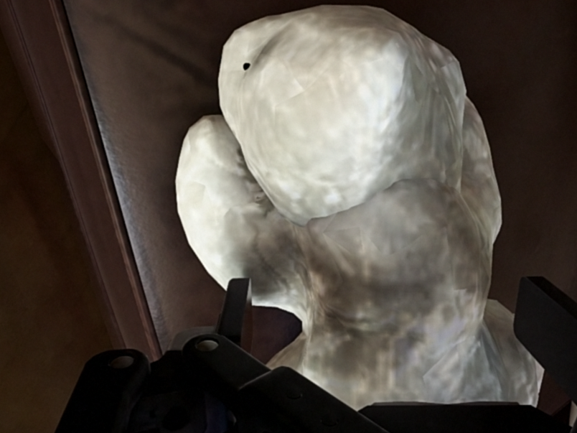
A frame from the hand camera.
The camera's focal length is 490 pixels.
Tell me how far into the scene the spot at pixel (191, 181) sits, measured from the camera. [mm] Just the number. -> 162
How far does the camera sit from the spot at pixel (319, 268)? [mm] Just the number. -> 135
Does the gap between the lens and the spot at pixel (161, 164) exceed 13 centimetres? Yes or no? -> Yes
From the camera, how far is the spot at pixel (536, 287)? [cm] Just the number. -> 14.7
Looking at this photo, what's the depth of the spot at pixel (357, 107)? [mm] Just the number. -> 110
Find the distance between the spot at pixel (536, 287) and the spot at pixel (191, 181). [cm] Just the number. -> 11.3
